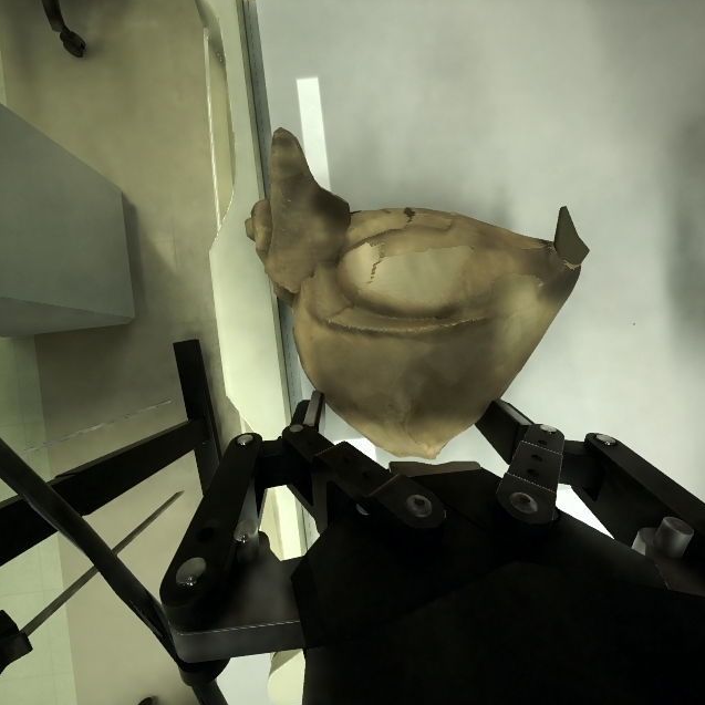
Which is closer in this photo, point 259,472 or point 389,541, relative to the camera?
point 389,541

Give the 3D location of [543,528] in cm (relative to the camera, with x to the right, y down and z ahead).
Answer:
(4.3, 3.9, 6.2)

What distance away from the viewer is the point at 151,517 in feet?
1.774

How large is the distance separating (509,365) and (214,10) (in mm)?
284

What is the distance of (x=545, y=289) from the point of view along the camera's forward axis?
4.84 inches

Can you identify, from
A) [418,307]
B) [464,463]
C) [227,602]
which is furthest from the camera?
[418,307]

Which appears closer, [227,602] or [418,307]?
[227,602]

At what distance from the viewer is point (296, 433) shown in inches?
4.21

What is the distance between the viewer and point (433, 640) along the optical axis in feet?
0.114

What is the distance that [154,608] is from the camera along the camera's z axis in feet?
0.254

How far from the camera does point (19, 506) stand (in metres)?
0.417

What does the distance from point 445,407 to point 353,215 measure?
106mm

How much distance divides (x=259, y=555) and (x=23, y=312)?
3.516ft

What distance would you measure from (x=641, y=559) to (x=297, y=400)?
0.542 ft

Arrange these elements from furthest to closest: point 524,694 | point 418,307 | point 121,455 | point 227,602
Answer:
1. point 121,455
2. point 418,307
3. point 227,602
4. point 524,694

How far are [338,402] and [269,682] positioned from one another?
0.600ft

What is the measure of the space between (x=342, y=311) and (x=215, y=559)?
0.096 metres

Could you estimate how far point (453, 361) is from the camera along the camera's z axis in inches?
4.73

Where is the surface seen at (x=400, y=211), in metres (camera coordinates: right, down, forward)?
(0.023, -0.069, 0.135)

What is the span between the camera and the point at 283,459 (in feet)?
0.338

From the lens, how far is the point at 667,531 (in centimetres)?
7.0

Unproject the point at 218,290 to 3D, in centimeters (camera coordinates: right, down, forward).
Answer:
(-8.7, -4.1, 17.9)

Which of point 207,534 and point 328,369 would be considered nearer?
point 207,534
